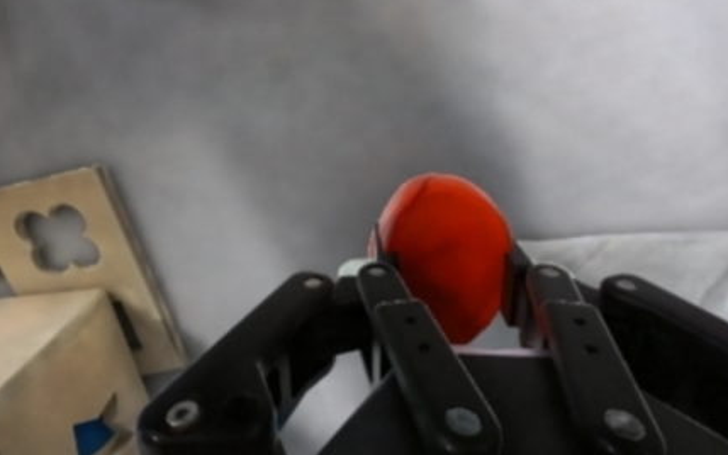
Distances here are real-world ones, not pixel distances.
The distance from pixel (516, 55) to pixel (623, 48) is 1.9 inches.
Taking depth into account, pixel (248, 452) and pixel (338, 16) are 6.9 inches apart.
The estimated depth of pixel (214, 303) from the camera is 9.8 inches.
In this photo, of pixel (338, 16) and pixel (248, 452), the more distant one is pixel (338, 16).
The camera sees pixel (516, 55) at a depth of 7.6 inches.
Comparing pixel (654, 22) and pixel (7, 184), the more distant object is pixel (7, 184).
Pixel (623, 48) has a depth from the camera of 7.5 inches.
